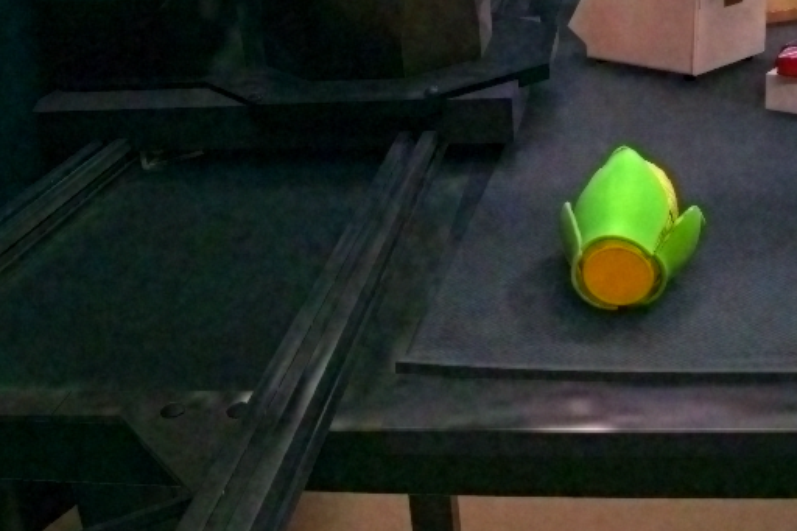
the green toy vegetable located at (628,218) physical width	0.045 m
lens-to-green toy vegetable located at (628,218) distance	0.378 m
